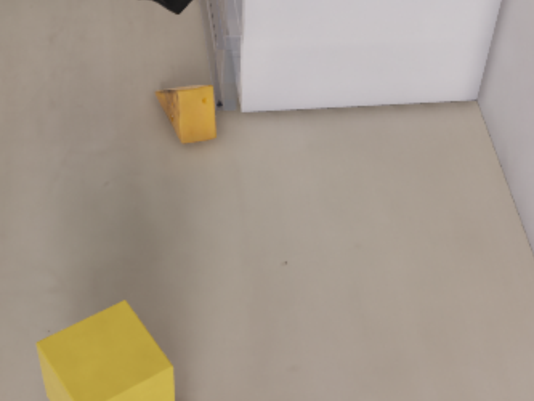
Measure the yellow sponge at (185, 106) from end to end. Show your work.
Physical size ≈ 5.2 cm
Edges: (183, 86), (191, 142)
Size in the image = √((191 − 183)² + (142 − 86)²) = 57 px
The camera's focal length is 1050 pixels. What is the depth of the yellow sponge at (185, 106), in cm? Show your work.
Depth = focal length × physical size / size in the image = 1050 × 5.2 / 57 = 95.8 cm
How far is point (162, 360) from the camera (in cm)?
63.3
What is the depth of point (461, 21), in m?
0.936
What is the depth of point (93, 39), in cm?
100.4
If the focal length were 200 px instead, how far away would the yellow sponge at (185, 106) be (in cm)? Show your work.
Depth = focal length × physical size / size in the image = 200 × 5.2 / 57 = 18.2 cm
